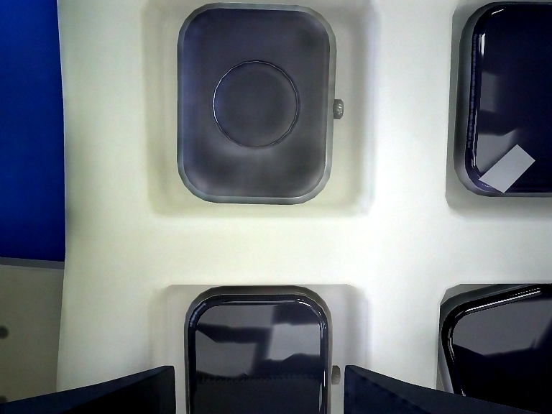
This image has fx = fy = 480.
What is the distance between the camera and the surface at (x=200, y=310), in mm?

The surface at (x=200, y=310) sits 126 mm from the camera.

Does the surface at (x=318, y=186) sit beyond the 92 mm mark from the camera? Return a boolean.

True

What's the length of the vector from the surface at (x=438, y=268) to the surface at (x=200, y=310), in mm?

The surface at (x=200, y=310) lies at a distance from the surface at (x=438, y=268) of about 63 mm.

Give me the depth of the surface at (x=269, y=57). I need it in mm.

The camera is separated from the surface at (x=269, y=57) by 117 mm.

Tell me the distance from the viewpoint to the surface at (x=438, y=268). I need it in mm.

The camera is separated from the surface at (x=438, y=268) by 123 mm.

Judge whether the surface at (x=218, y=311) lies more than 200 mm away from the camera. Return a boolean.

False

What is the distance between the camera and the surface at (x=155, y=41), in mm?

In this image, the depth of the surface at (x=155, y=41) is roughly 122 mm.

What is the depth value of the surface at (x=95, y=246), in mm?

The distance between the lens and the surface at (x=95, y=246) is 120 mm.

